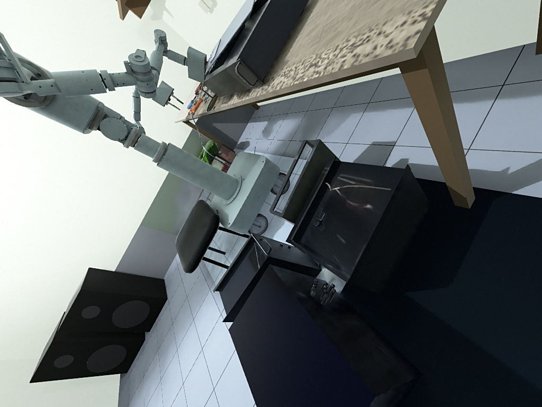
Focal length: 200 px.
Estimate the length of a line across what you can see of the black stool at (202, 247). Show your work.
Physical size ≈ 38.2 cm
Edge pixels: (186, 272), (219, 223)
Size in pixels = √((219 − 186)² + (272 − 223)²) = 59 px
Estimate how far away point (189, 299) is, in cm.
201.9
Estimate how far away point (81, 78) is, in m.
0.67
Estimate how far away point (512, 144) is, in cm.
75.6
